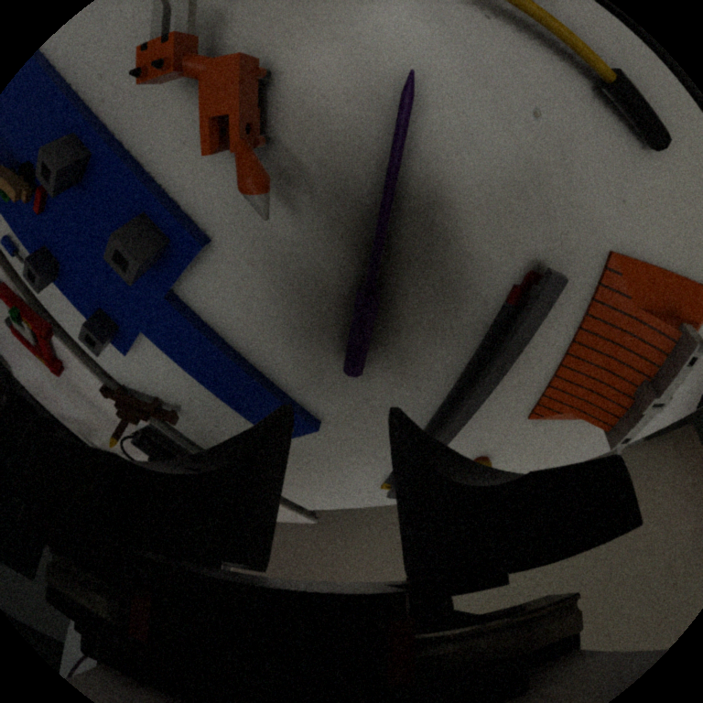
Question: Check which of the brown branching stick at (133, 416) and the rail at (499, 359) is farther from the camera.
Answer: The brown branching stick lies farther out.

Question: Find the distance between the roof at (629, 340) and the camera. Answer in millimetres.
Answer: Approximately 144 millimetres.

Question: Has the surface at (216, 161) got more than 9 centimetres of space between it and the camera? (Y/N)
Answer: Y

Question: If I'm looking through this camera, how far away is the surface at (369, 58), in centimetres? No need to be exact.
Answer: Depth: 9 centimetres.

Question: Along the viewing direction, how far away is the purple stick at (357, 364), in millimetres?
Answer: The purple stick at (357, 364) sits about 200 millimetres away.

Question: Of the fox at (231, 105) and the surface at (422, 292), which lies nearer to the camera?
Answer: The fox at (231, 105) is closest.

